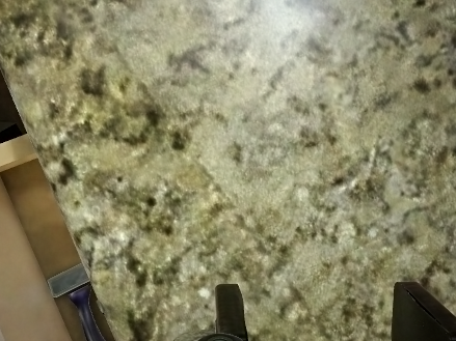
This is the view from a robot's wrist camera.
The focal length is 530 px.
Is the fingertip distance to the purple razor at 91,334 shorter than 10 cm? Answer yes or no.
no
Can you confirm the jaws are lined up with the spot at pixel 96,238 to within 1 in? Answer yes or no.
no
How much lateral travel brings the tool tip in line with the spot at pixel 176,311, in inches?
left: 1.9 in
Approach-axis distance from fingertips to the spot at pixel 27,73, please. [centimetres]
8.4 cm
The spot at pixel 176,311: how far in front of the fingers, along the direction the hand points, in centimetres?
7.9 cm
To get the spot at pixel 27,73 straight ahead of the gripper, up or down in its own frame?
up
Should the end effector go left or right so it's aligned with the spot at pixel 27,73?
left
